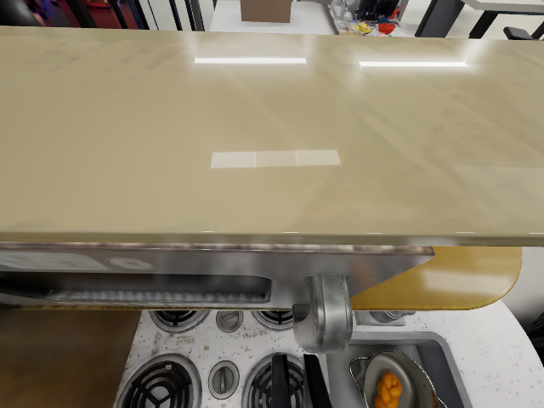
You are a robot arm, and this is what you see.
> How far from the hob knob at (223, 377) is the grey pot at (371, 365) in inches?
12.0 inches
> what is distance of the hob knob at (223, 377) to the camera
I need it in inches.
13.9 inches
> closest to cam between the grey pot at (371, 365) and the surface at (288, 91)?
the surface at (288, 91)
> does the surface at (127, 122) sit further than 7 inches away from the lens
no
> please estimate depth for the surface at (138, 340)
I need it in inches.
15.6 inches
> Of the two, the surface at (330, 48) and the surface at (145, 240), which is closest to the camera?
the surface at (145, 240)
